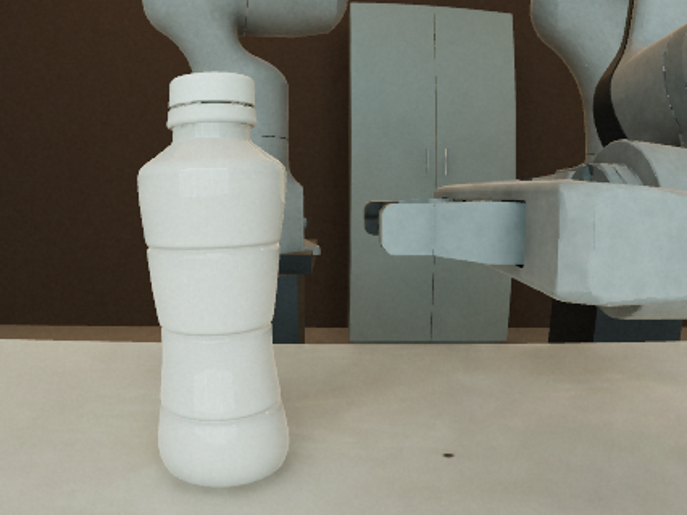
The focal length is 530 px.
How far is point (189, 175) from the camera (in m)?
0.194
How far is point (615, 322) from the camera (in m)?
0.580
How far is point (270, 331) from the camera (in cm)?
23.8
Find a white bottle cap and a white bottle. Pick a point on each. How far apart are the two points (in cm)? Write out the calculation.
White bottle cap: at (204, 89), depth ~ 20.0 cm
White bottle: at (207, 293), depth ~ 20.9 cm
Gap across the image ~ 8.4 cm
Depth gap = 20.9 - 20.0 = 0.9 cm
Straight-line distance = sqrt(gap across the image**2 + depth gap**2) = sqrt(8.4**2 + 0.9**2) = 8.4 cm
